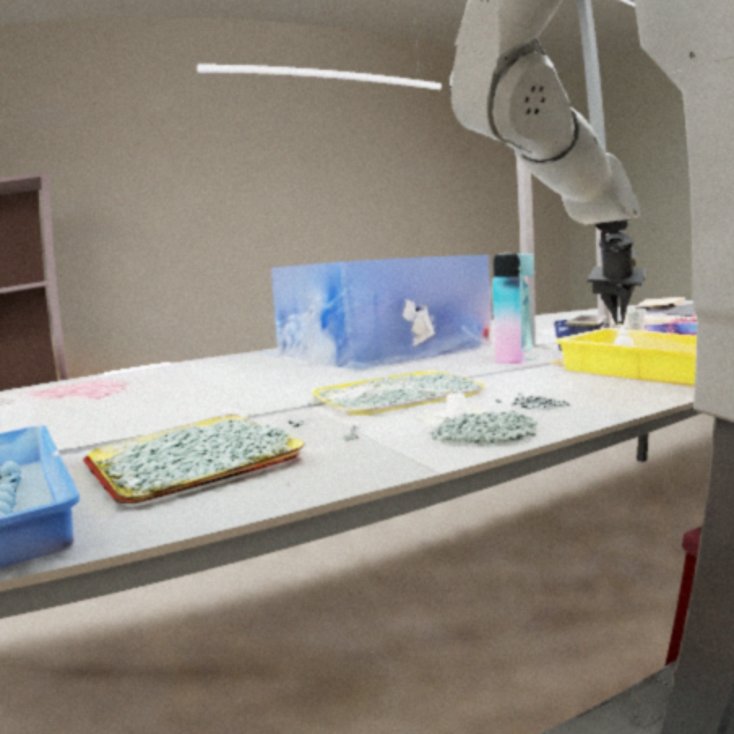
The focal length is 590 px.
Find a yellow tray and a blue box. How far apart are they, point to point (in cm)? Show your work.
Yellow tray: pixel (104, 450), depth ≈ 77.9 cm
Blue box: pixel (427, 301), depth ≈ 140.9 cm
Gap across the image ≈ 58.6 cm
Depth gap = 140.9 − 77.9 = 63.0 cm
Distance = √(gap across the image² + depth gap²) = √(58.6² + 63.0²) = 86.0 cm
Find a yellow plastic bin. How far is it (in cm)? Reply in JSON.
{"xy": [660, 362], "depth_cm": 101.8}
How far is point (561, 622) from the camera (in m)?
1.544
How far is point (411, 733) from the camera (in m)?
1.177
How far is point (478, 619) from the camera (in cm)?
160.0
